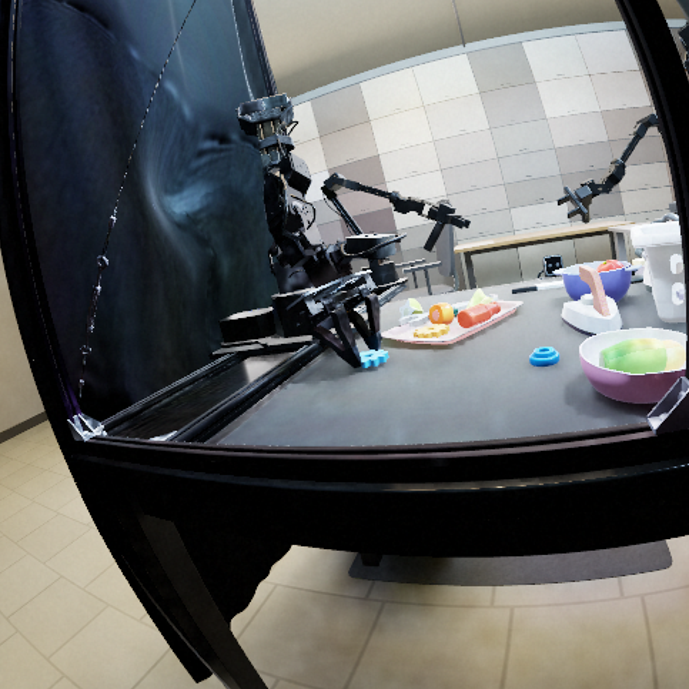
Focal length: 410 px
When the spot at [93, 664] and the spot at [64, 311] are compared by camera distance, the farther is the spot at [93, 664].
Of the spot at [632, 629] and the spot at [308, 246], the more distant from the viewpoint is the spot at [632, 629].
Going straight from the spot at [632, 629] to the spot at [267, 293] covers 47.5 inches.
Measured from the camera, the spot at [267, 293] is 37.5 inches away.
